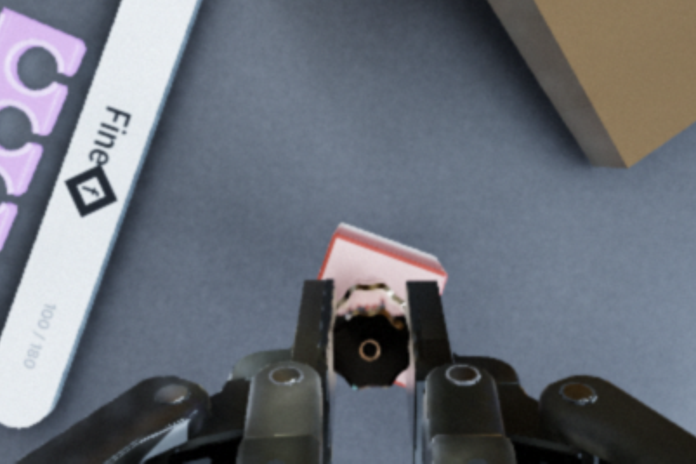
To be level with the white nail file at pixel (131, 84), the gripper must still advance 0.106 m.
The lateral shift required before the jaws line up with the white nail file at pixel (131, 84) is 0.075 m left.
